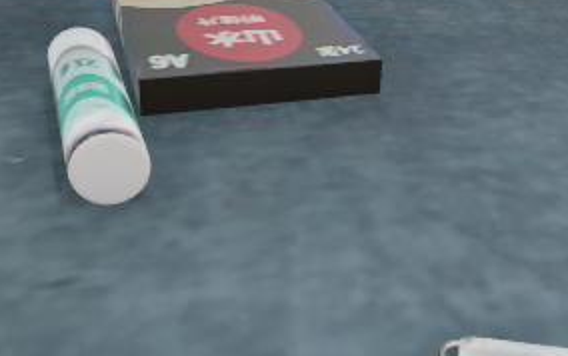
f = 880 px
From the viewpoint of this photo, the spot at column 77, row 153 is 27.9 centimetres away.
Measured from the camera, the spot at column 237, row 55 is 37.0 centimetres away.
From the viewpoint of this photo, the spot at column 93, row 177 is 28.4 centimetres away.
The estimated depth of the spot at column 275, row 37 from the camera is 39.1 centimetres.
